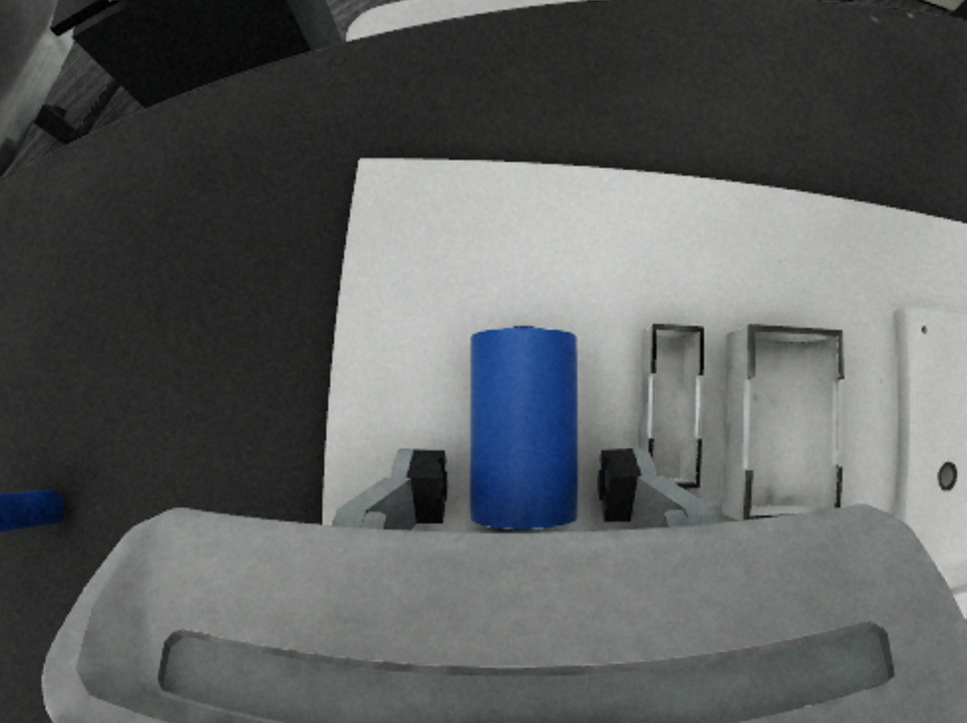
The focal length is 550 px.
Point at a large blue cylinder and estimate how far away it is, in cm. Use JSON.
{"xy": [513, 429], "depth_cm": 15.1}
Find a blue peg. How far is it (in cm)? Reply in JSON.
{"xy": [26, 508], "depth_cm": 15.6}
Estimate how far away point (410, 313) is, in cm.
19.1
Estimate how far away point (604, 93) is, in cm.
21.6
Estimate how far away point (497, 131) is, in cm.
21.3
